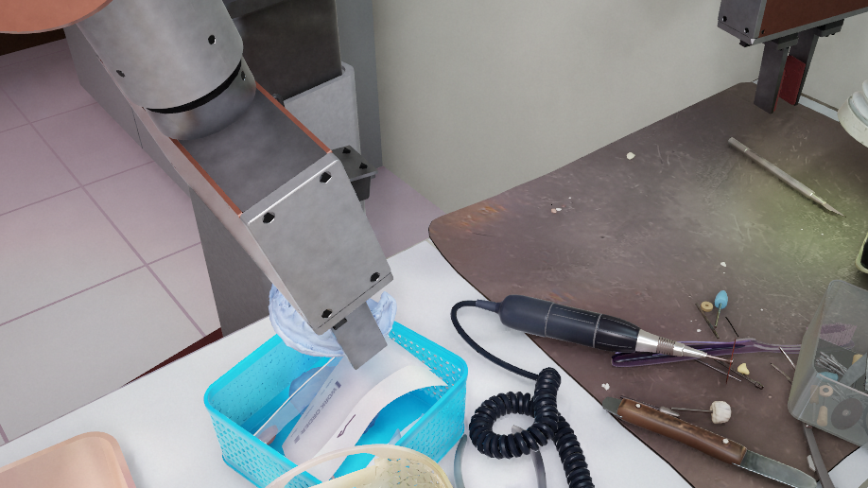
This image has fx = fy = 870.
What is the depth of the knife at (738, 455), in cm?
57.0
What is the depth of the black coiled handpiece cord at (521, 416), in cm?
61.2
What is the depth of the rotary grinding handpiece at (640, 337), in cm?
66.4
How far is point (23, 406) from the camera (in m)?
1.66
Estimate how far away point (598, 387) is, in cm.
65.3
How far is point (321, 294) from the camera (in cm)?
37.5
